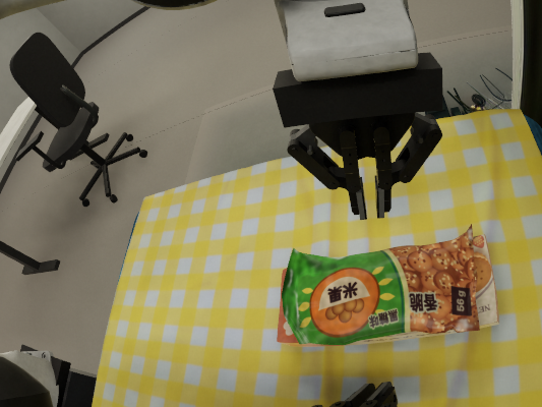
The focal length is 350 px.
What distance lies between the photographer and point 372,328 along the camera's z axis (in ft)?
0.968

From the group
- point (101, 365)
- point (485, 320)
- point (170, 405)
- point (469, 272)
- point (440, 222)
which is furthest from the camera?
point (101, 365)

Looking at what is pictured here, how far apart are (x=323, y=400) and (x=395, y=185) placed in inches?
10.82

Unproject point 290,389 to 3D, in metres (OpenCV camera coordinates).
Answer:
(0.023, 0.207, 0.357)

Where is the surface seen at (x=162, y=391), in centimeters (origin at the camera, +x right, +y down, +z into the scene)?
(-15.0, 25.9, 42.5)

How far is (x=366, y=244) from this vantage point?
1.354ft

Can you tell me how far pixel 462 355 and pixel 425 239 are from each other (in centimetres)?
13.9

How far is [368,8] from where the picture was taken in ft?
0.524

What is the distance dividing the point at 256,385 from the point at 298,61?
0.355m

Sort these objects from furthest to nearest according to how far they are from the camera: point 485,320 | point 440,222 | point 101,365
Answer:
point 101,365, point 440,222, point 485,320

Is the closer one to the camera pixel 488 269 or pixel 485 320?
pixel 485 320

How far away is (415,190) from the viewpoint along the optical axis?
16.53 inches

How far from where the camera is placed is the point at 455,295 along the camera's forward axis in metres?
0.282

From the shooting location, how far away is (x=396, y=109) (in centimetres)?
17.9

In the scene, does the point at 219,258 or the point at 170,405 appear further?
the point at 219,258

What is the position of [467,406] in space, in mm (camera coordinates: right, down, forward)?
(193, 192, 265)

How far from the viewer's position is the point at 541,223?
31.9 cm

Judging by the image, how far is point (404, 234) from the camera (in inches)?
15.63

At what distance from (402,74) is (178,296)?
44.6cm

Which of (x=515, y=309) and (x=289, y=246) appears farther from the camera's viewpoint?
(x=289, y=246)

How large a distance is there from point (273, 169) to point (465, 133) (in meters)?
0.294

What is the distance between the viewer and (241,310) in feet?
1.451

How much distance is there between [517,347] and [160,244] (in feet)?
1.779
